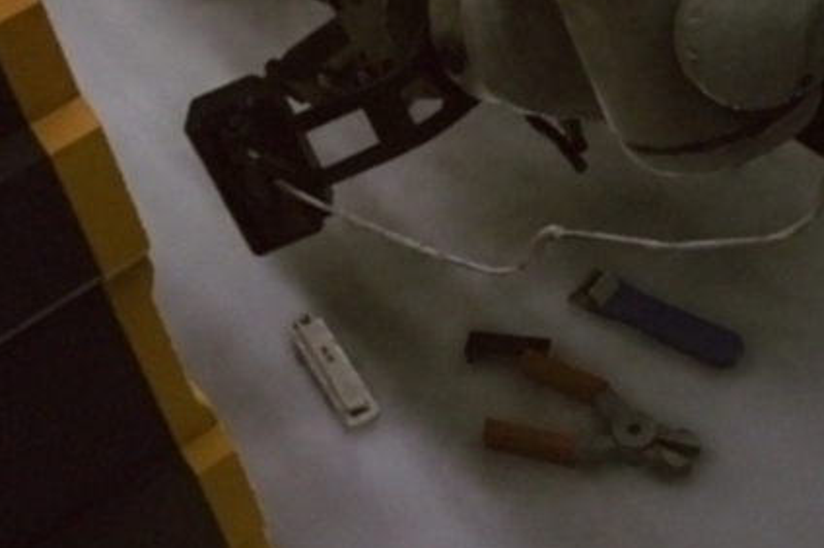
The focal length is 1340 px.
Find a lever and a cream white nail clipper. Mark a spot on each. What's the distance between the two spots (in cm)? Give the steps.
Lever: pixel (690, 337), depth ≈ 60.0 cm
Cream white nail clipper: pixel (343, 383), depth ≈ 61.4 cm
Gap in the image plane ≈ 15.8 cm
Depth gap = 61.4 - 60.0 = 1.4 cm
Straight-line distance = √(gap in the image plane² + depth gap²) = √(15.8² + 1.4²) = 15.9 cm
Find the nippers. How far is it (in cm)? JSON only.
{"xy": [657, 444], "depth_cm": 56.4}
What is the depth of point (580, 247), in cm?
66.3
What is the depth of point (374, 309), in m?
0.659
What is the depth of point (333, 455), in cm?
60.1
